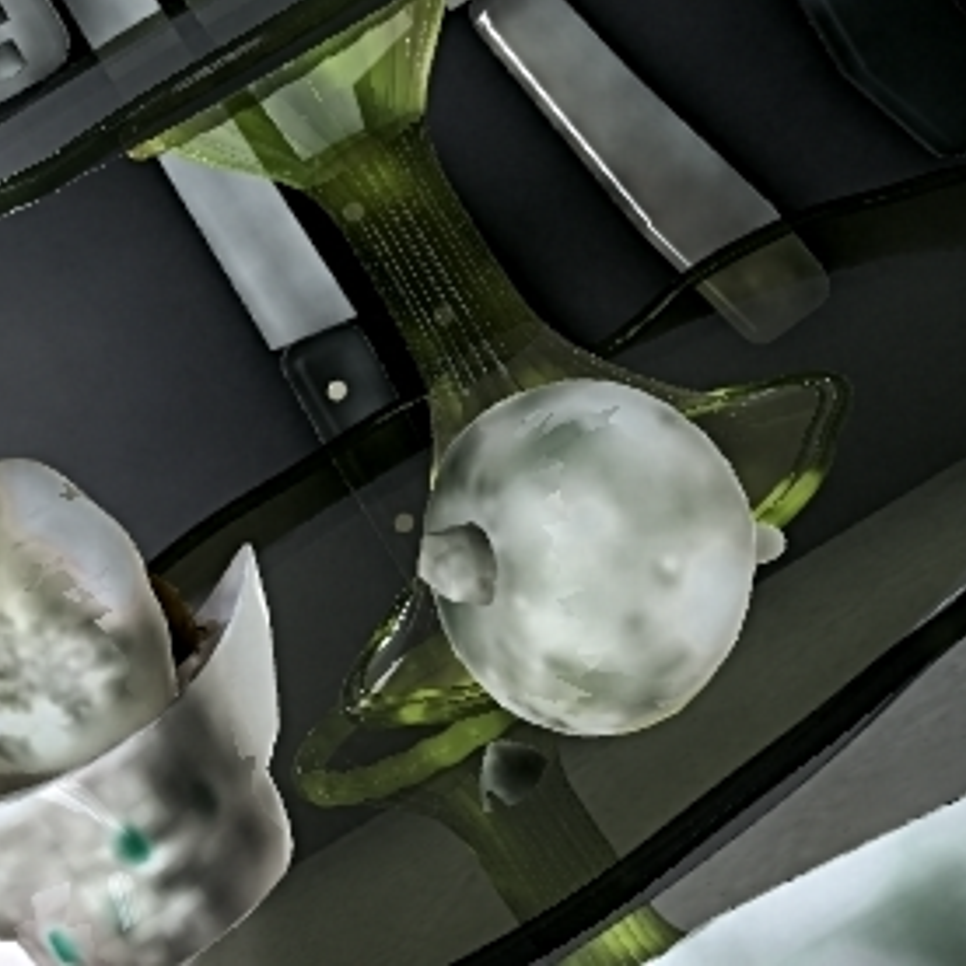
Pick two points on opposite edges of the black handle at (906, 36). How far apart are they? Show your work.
Actual size: about 3.5 cm
Edge pixels: (850, 81), (952, 0)
Apparent size = sqrt((952 - 850)^2 + (81 - 0)^2) = 130 px
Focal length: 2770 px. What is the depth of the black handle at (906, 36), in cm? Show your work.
Depth = focal length * actual size / apparent size = 2770 * 3.5 / 130 = 74.6 cm
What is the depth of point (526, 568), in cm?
40.5
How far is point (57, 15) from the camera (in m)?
0.710
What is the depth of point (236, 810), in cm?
42.3
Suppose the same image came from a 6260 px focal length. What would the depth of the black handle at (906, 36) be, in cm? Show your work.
Depth = focal length * actual size / apparent size = 6260 * 3.5 / 130 = 168.5 cm
